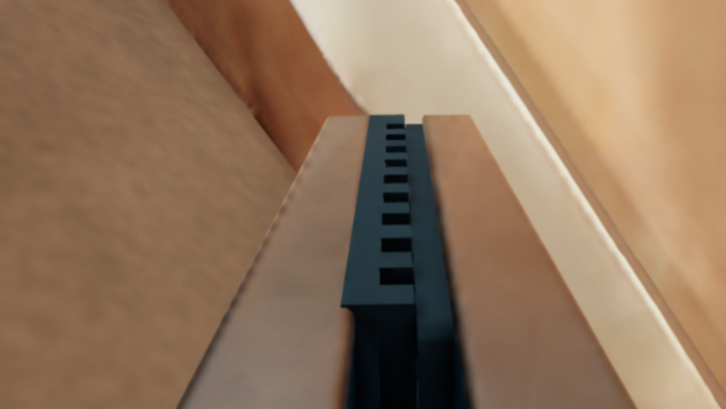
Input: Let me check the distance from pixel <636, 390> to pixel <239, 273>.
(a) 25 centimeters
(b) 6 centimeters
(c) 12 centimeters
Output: (c) 12 centimeters
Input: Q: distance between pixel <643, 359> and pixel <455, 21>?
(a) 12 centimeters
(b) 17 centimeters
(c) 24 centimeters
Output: (a) 12 centimeters
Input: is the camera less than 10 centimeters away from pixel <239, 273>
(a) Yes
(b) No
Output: (b) No
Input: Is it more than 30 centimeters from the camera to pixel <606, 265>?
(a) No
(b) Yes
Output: (a) No
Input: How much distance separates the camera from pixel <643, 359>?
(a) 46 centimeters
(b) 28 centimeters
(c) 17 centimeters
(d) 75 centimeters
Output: (c) 17 centimeters
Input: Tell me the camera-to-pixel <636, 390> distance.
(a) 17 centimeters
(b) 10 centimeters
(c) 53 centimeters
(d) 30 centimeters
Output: (a) 17 centimeters
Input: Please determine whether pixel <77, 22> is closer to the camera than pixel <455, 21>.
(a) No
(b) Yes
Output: (a) No
